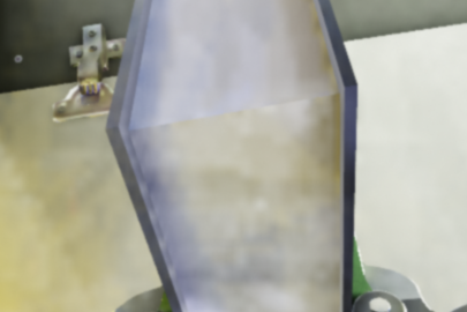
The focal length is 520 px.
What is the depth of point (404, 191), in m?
0.386
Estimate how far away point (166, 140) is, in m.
0.079
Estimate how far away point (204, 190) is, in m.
0.086
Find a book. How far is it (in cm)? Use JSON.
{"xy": [230, 157], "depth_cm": 8.2}
